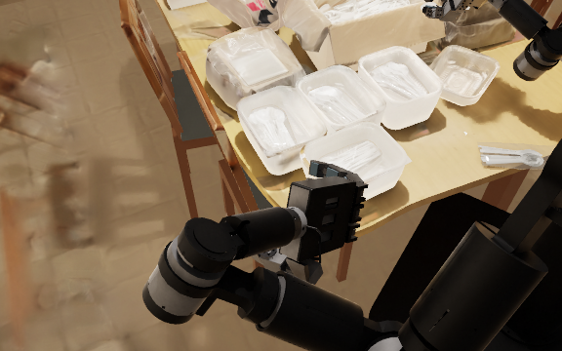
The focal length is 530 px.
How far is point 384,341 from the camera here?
62.1 centimetres

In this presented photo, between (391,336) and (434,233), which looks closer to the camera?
(391,336)

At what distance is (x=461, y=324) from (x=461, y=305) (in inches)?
0.74

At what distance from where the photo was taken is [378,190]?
110.2 centimetres

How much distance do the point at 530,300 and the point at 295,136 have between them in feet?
2.143

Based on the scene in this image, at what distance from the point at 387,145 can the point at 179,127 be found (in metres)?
0.723

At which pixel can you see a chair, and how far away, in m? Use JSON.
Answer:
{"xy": [190, 129], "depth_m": 1.626}

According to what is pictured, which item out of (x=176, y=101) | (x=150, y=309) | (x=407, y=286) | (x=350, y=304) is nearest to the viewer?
(x=150, y=309)

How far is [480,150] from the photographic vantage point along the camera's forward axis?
1.185m

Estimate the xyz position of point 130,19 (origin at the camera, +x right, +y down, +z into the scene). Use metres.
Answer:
(-0.386, -0.401, 1.344)

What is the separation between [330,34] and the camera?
4.076 feet

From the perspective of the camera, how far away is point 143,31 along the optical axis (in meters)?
1.521

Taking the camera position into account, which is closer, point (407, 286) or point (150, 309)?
point (150, 309)

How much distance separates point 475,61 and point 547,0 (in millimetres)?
416

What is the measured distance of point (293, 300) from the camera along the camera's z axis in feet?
1.907

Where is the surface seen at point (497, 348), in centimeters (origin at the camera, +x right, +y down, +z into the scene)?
(52.8, 42.3, 130.9)

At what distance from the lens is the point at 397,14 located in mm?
1284

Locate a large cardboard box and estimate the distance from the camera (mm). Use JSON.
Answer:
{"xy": [356, 34], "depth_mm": 1266}

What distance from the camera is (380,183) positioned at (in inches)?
42.34
